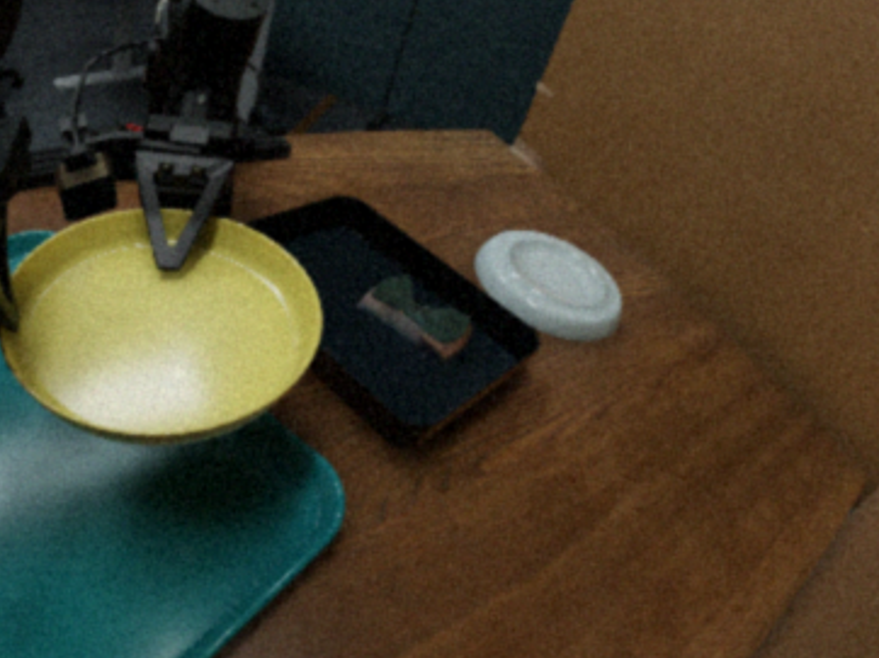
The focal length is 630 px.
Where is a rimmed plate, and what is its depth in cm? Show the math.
Pixel: (586, 312)
Opposite edges: (490, 239), (614, 331)
Size in pixels = √((614 − 490)² + (331 − 239)²) = 154 px
Real size ≈ 17.5 cm
Distance from the camera = focal length × real size ÷ size in pixels = 630 × 17.5 ÷ 154 = 71.6 cm
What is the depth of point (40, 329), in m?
0.303
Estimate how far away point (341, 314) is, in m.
0.554
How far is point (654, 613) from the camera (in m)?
0.429
